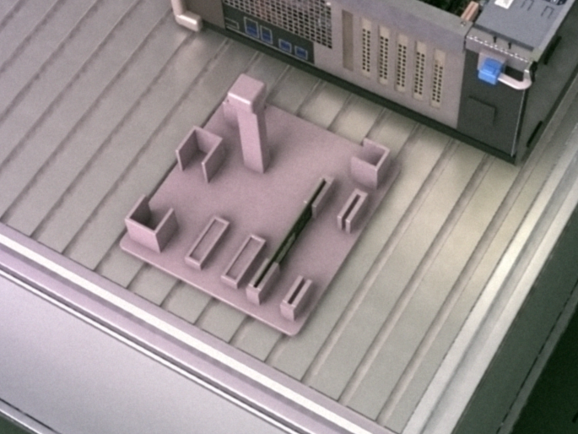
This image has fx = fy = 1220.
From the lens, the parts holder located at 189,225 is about 1.2 metres away.
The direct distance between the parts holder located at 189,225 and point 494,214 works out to 0.3 metres.
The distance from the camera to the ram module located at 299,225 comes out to 1.2 metres.
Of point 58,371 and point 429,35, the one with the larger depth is point 58,371.
